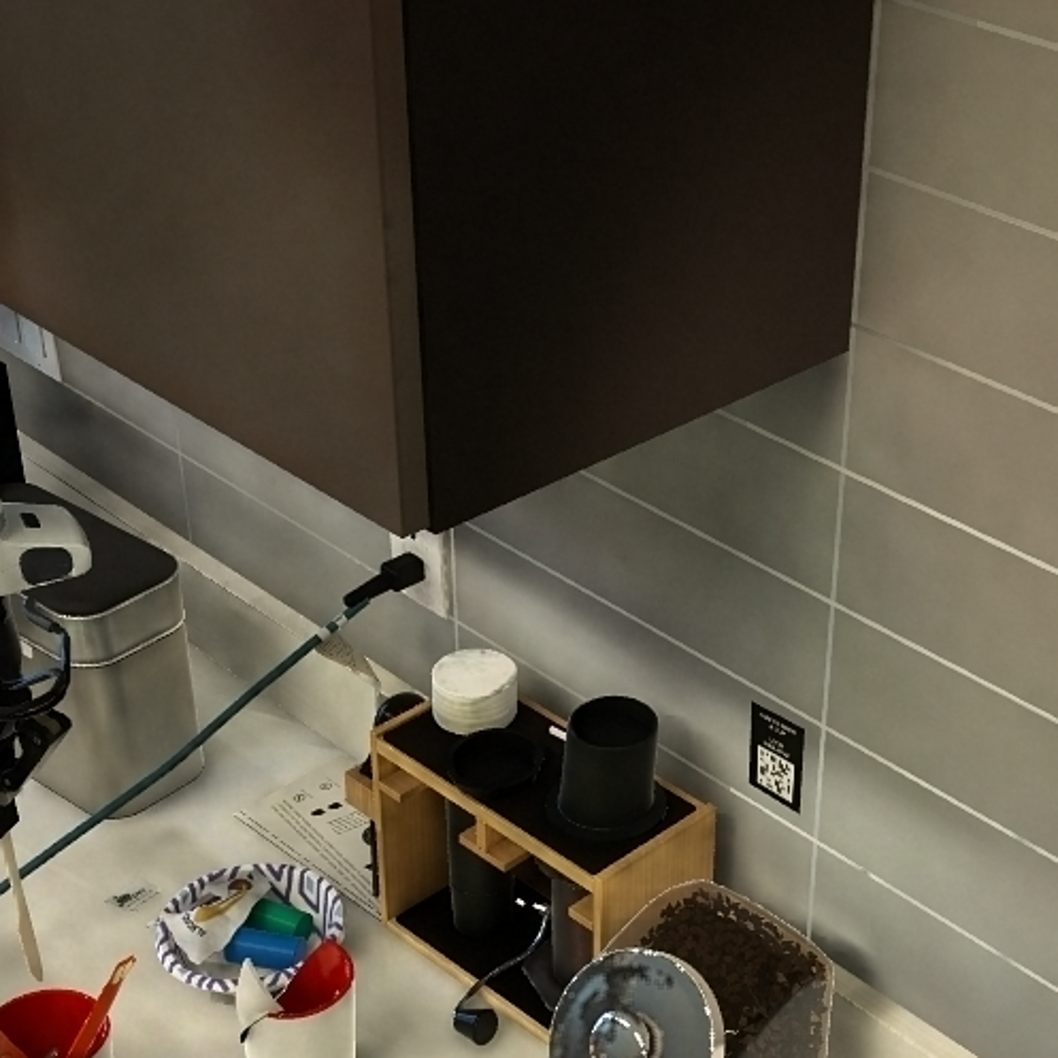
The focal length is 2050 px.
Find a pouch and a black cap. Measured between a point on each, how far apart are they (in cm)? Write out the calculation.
Pouch: at (220, 907), depth ≈ 163.9 cm
Black cap: at (486, 758), depth ≈ 156.4 cm
Offset across the image ≈ 25.5 cm
Depth offset = 163.9 - 156.4 = 7.5 cm
Straight-line distance = sqrt(offset across the image^2 + depth offset^2) = sqrt(25.5^2 + 7.5^2) = 26.6 cm
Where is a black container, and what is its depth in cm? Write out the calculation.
Position in the image: (580, 805)
Edges: (605, 696), (605, 845)
Apparent size = 845 - 696 = 149 px
Real size ≈ 11.0 cm
Distance = focal length * real size / apparent size = 2050 * 11.0 / 149 = 151.3 cm
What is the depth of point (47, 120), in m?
1.156
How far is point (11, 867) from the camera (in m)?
1.364
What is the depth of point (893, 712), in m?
1.383
